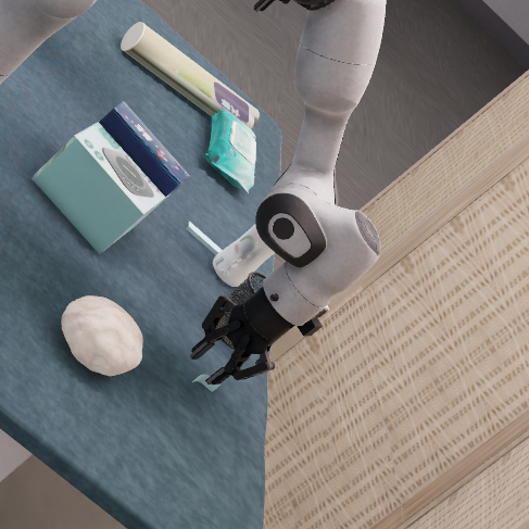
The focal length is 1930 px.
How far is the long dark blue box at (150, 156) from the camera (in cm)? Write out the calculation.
Physical size: about 16.0 cm
Edge pixels: (110, 111), (179, 187)
Apparent size = sqrt((179 - 110)^2 + (187 - 111)^2) = 103 px
Distance from the camera = focal length * physical size / apparent size = 1930 * 16.0 / 103 = 299.8 cm
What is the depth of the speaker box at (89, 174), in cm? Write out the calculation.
Physical size: about 16.2 cm
Edge pixels: (63, 146), (135, 225)
Apparent size = sqrt((135 - 63)^2 + (225 - 146)^2) = 107 px
Distance from the camera = focal length * physical size / apparent size = 1930 * 16.2 / 107 = 292.2 cm
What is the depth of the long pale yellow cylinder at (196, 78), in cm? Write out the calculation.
Physical size: about 6.1 cm
Edge pixels: (184, 95), (204, 69)
Apparent size = sqrt((204 - 184)^2 + (95 - 69)^2) = 33 px
Distance from the camera = focal length * physical size / apparent size = 1930 * 6.1 / 33 = 356.8 cm
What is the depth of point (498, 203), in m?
3.817
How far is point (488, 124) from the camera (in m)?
4.169
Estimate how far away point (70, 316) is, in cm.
268.2
